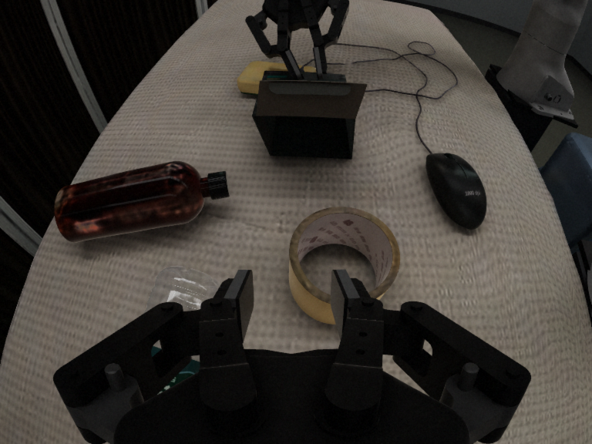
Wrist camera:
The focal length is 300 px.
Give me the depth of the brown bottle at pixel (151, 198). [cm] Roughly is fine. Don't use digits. twenty-six centimetres
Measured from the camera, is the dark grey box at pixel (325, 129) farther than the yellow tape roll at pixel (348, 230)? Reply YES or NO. YES
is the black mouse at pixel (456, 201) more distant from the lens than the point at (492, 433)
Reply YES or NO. YES
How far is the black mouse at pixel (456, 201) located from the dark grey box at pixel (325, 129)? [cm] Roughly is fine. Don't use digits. twenty centimetres
